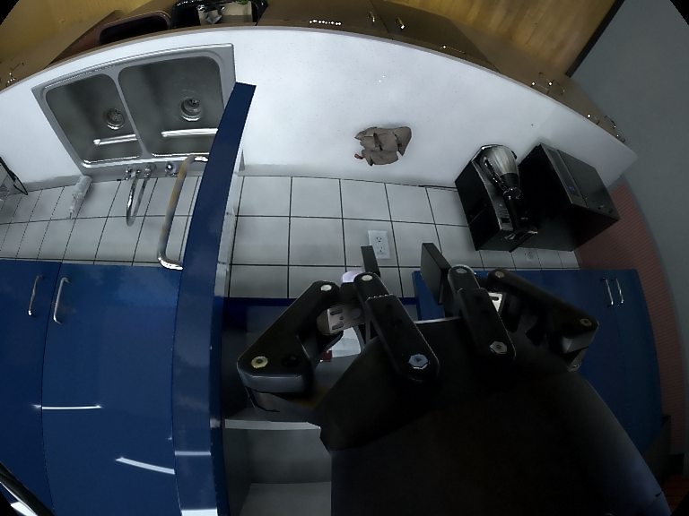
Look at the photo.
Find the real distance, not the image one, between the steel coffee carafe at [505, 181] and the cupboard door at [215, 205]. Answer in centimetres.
approx. 109.6cm
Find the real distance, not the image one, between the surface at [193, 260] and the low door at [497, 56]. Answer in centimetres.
approx. 140.3cm
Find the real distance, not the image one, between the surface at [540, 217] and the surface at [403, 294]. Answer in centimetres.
approx. 66.4cm
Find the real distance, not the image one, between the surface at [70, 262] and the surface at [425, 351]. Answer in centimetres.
approx. 136.1cm
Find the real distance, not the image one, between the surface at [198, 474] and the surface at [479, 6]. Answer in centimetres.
approx. 196.2cm
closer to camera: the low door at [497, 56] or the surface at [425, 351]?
the surface at [425, 351]
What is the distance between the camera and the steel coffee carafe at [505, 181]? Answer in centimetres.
approx. 95.7cm
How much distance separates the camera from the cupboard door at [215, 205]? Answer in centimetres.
approx. 15.2cm
